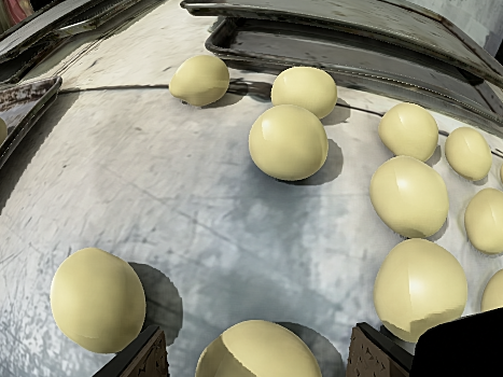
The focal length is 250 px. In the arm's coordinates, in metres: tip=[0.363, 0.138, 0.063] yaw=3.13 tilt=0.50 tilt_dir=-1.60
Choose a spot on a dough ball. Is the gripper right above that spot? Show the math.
Dough ball: pixel (492, 235)
Spot straight below the gripper: (258, 360)
Offset right in the image ≈ 0.177 m
Offset up in the image ≈ 0.051 m
Image right, in the arm's axes = (cos(yaw), sin(yaw)) = (cos(3.13), sin(3.13)) = (-1.000, 0.012)
Image up, in the arm's axes = (-sin(yaw), cos(yaw)) = (-0.012, -1.000)
Move = offset right × image right + offset up × image up = 0.177 × (-1.000, 0.012) + 0.051 × (-0.012, -1.000) = (-0.178, -0.049) m
Target = tip + move = (0.363, 0.138) + (-0.178, -0.049) = (0.185, 0.089) m
Distance to move = √((-0.178)² + (-0.049)²) = 0.185 m
Lined up (within 0.02 m)? 0.185 ≥ 0.02, so no
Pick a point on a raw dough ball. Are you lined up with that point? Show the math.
Raw dough ball: pixel (80, 309)
Spot straight below the gripper: (258, 360)
Offset right in the image ≈ -0.080 m
Offset up in the image ≈ 0.015 m
Image right, in the arm's axes = (cos(yaw), sin(yaw)) = (cos(3.13), sin(3.13)) = (-1.000, 0.012)
Image up, in the arm's axes = (-sin(yaw), cos(yaw)) = (-0.012, -1.000)
Move = offset right × image right + offset up × image up = -0.080 × (-1.000, 0.012) + 0.015 × (-0.012, -1.000) = (0.080, -0.016) m
Target = tip + move = (0.363, 0.138) + (0.080, -0.016) = (0.443, 0.122) m
Distance to move = √(0.080² + (-0.016)²) = 0.082 m
Lined up (within 0.02 m)? 0.082 ≥ 0.02, so no
